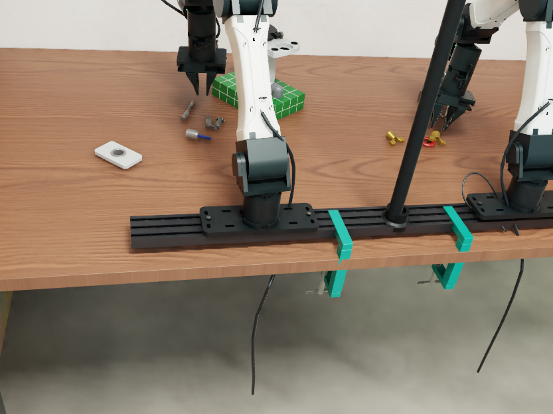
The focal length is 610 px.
the white rectangular plate near [129, 156] observed depth ... 122 centimeters
which nearer point [218, 81] vs point [475, 255] ... Point [475, 255]
Euclidean the white rectangular plate near [129, 156]–point [180, 345] ... 78 centimeters
